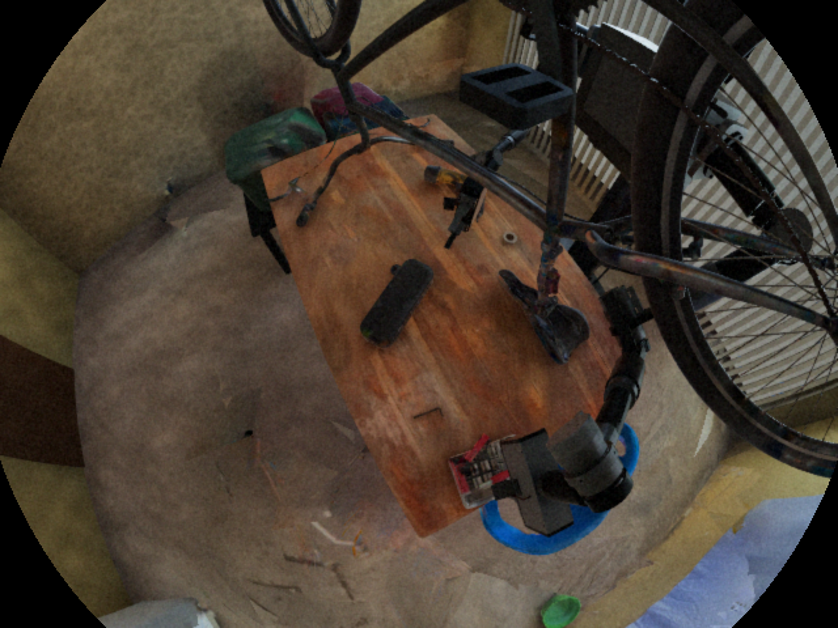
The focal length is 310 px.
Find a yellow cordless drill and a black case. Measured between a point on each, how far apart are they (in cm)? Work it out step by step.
Yellow cordless drill: pixel (452, 177), depth ≈ 84.0 cm
Black case: pixel (382, 334), depth ≈ 64.1 cm
Difference in the image plane ≈ 48.0 cm
Depth difference = 84.0 - 64.1 = 19.9 cm
Distance = √(difference in the image plane² + depth difference²) = √(48.0² + 19.9²) = 52.0 cm
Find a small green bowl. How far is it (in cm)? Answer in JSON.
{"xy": [561, 618], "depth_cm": 89.2}
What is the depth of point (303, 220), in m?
0.787
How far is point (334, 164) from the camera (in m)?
0.822
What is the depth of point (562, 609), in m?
0.926
